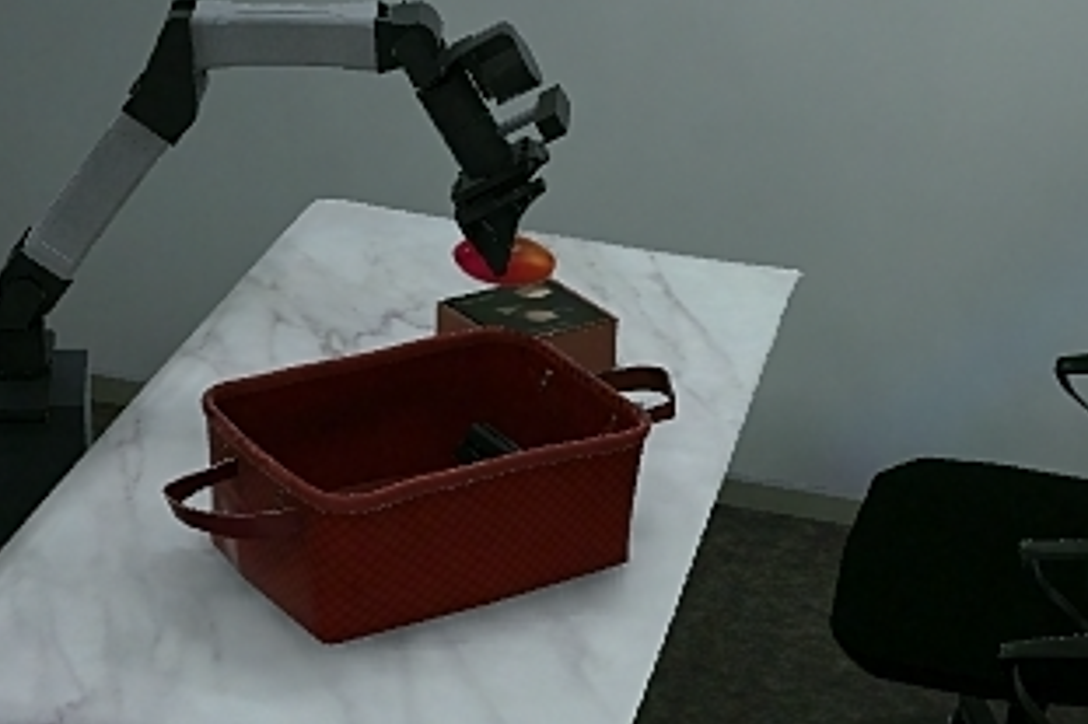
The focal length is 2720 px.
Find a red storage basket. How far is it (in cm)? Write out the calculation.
Position in the image: (421, 536)
Edges: (200, 530), (650, 430)
Apparent size = √((650 - 200)² + (530 - 430)²) = 461 px
Physical size ≈ 43.4 cm
Distance from the camera = focal length · physical size / apparent size = 2720 · 43.4 / 461 = 256.1 cm
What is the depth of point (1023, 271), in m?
4.154
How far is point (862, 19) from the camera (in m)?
3.987
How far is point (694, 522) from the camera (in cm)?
281.6
